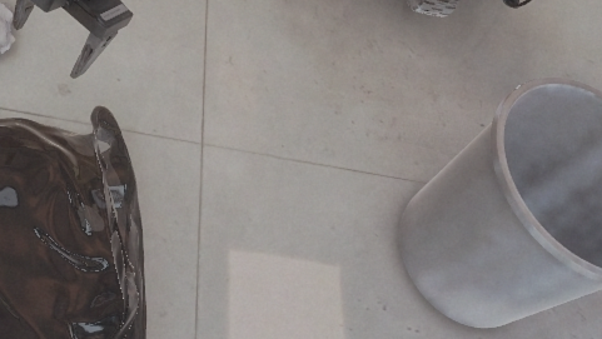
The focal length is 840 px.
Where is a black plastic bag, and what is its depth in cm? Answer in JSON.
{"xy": [48, 267], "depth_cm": 81.3}
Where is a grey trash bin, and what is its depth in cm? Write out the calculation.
Position in the image: (540, 161)
Edge pixels: (515, 88), (515, 320)
Apparent size = 320 - 88 = 232 px
True size ≈ 26.4 cm
Distance = focal length × true size / apparent size = 840 × 26.4 / 232 = 95.6 cm
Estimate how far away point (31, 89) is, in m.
0.965
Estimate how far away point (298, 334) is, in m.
0.914
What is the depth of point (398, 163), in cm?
108.6
